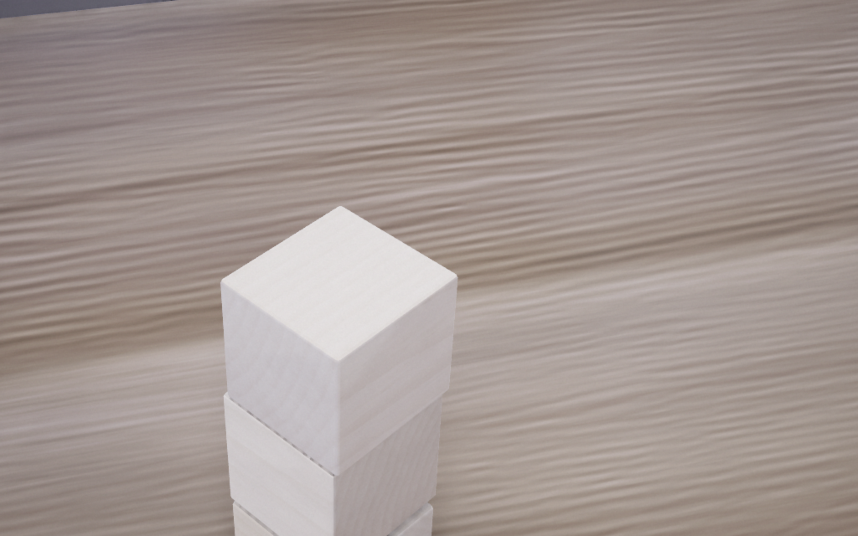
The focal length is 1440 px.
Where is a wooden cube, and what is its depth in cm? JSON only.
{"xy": [331, 337], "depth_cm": 24.0}
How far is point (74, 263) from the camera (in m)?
0.387
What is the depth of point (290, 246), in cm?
25.7
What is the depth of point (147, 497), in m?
0.327
